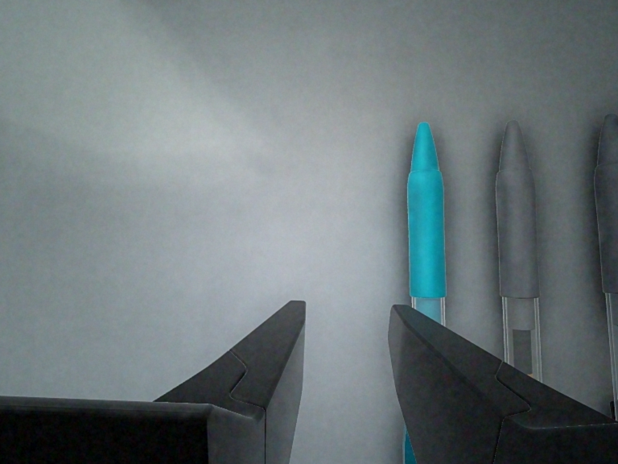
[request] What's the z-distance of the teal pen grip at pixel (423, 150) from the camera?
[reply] ~13.7 centimeters
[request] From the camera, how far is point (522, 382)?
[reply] ~6.5 centimeters
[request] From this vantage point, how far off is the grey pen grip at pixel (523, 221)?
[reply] ~13.1 centimeters
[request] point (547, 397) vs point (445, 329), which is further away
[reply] point (445, 329)
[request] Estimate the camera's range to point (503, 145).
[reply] ~13.8 centimeters
